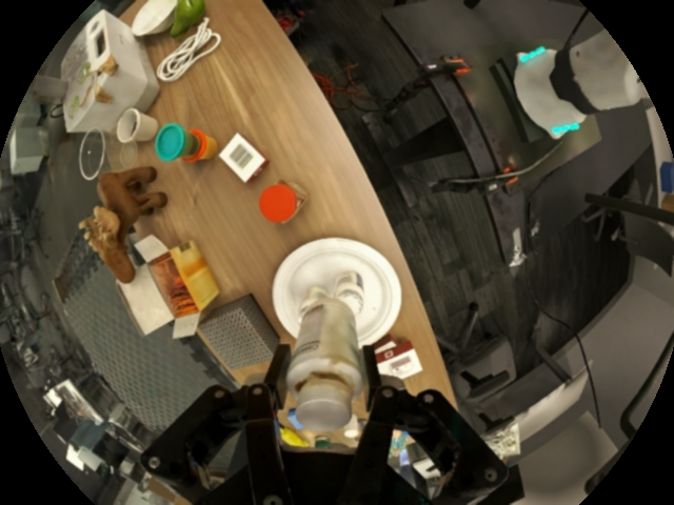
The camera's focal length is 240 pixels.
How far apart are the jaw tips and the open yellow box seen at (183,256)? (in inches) 12.5 inches
